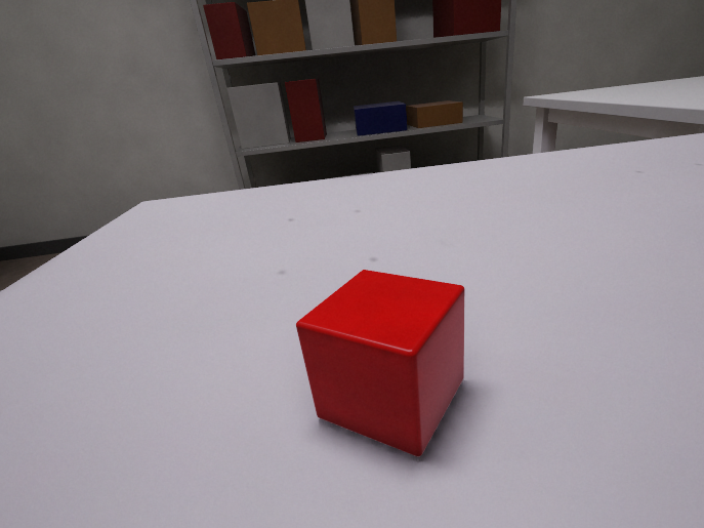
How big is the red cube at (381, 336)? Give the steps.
Real size: about 5.4 cm
Edges: (366, 436), (392, 273)
Apparent size = sqrt((392 - 366)^2 + (436 - 273)^2) = 165 px
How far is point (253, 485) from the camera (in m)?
0.118
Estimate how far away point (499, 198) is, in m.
0.345
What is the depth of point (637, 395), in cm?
13.5
